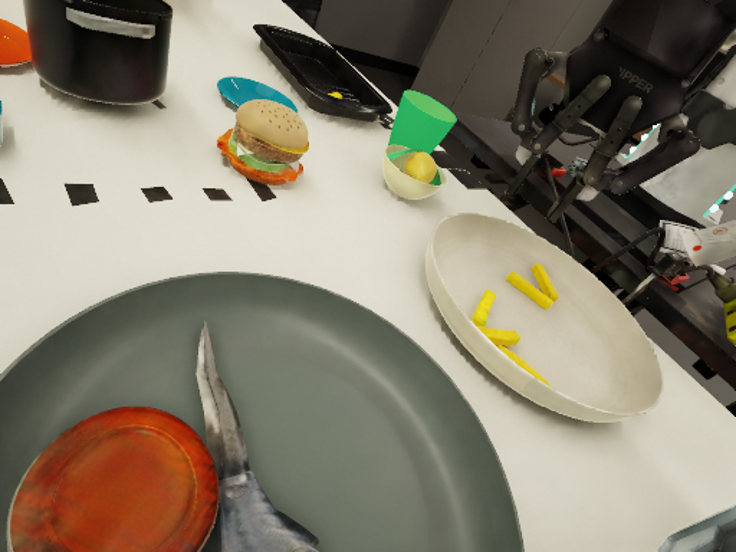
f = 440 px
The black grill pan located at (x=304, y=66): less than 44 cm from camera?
no
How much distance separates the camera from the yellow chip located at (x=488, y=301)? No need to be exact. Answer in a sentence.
The camera is 41 cm from the yellow chip located at (x=488, y=301).
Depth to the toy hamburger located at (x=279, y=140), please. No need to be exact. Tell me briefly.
40 cm, roughly.
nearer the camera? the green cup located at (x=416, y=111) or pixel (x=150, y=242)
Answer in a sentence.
That would be pixel (x=150, y=242).
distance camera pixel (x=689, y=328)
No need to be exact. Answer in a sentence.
The depth is 54 cm.
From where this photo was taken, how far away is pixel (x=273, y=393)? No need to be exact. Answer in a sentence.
I'd say 26 cm.
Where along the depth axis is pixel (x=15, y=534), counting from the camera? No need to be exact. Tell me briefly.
15 cm.
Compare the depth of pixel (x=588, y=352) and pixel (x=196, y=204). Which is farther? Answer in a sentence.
Pixel (x=588, y=352) sits farther back.
